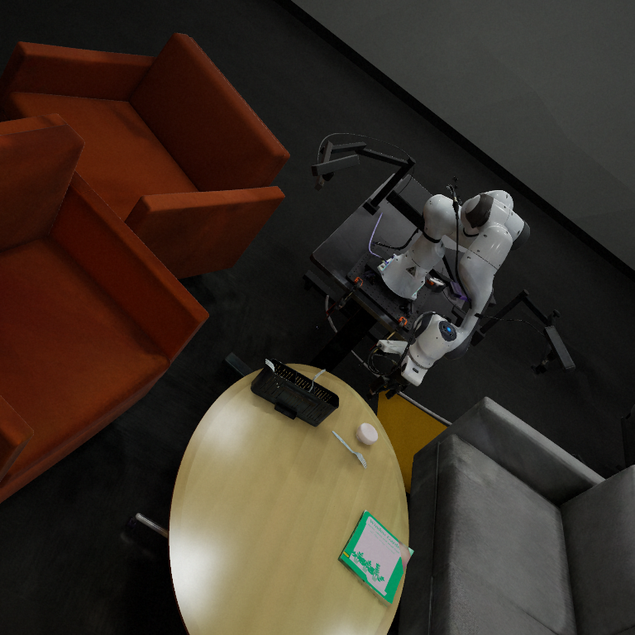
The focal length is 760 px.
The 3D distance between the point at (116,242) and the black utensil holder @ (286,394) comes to 70 cm.
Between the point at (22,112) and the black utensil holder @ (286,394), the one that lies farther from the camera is the point at (22,112).
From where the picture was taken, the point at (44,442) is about 195 cm away.
